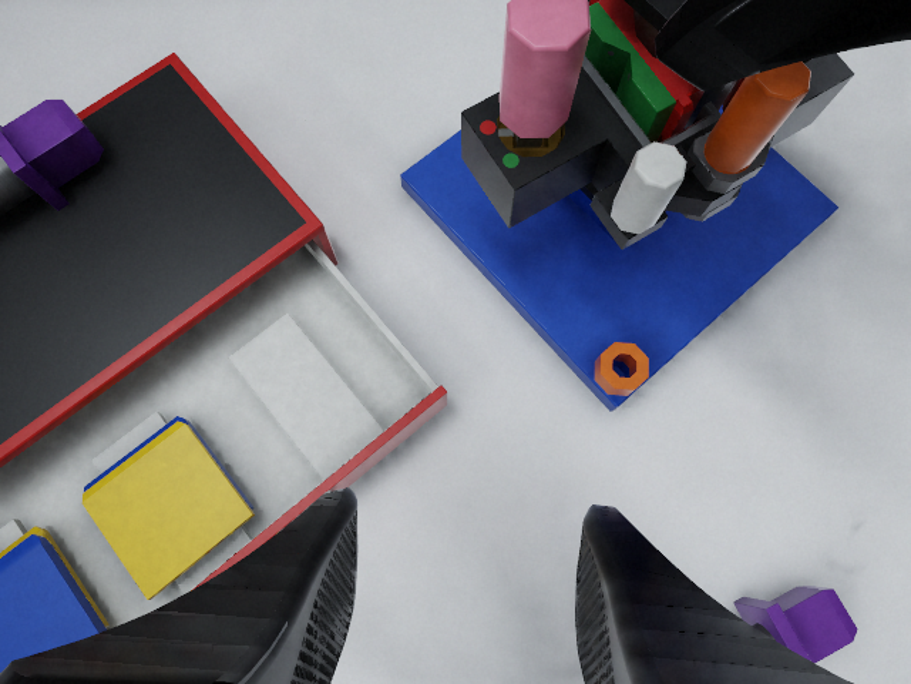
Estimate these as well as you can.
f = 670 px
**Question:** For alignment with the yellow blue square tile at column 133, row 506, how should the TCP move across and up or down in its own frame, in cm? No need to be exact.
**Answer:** Left by 13 centimetres / down by 6 centimetres.

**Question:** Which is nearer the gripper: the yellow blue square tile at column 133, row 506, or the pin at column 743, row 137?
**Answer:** The pin.

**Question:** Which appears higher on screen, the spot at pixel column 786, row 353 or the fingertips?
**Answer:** The spot at pixel column 786, row 353.

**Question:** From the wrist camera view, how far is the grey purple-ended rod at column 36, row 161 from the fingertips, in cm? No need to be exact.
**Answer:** Roughly 23 centimetres.

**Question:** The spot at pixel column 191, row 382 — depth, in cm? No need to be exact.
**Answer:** Roughly 29 centimetres.

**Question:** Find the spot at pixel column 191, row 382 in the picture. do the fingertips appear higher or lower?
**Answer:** Lower.

